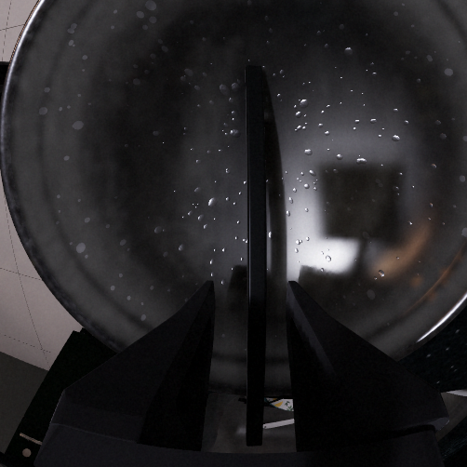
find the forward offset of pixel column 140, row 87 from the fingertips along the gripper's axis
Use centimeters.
Approximately 3.3 cm.
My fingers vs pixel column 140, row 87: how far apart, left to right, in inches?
Maybe 1.8 in left.
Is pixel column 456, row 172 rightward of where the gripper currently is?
Yes
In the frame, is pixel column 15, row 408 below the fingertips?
Yes.
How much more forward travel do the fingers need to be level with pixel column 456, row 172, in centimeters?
Around 1.2 cm forward.
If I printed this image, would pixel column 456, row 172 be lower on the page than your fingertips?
No.
